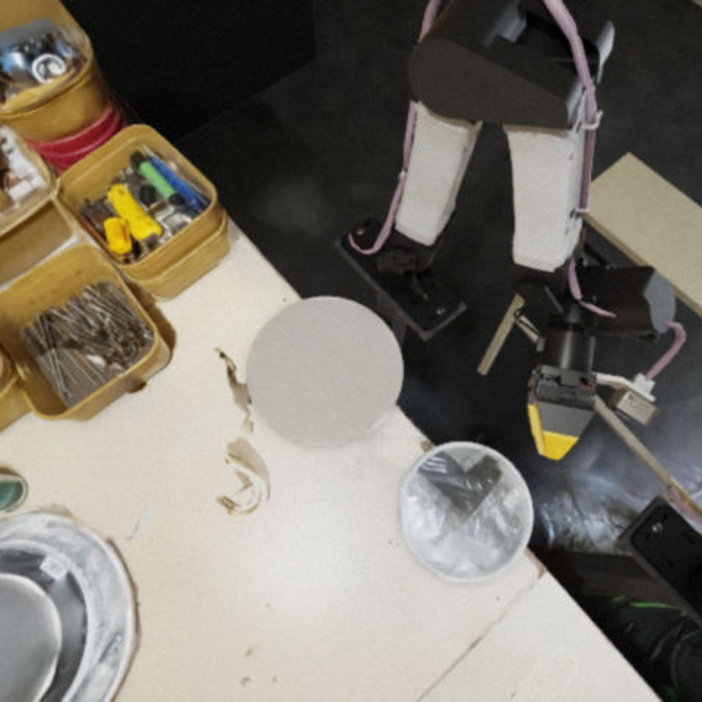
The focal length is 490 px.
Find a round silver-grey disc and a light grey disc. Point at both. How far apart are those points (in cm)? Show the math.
Round silver-grey disc: at (458, 509), depth ≈ 61.1 cm
Light grey disc: at (334, 385), depth ≈ 65.7 cm
Difference in the image plane ≈ 21.9 cm
Depth difference = 65.7 − 61.1 = 4.6 cm
Straight-line distance = √(difference in the image plane² + depth difference²) = √(21.9² + 4.6²) = 22.4 cm
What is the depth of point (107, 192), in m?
0.69
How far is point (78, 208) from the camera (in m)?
0.68
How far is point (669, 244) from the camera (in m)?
1.14
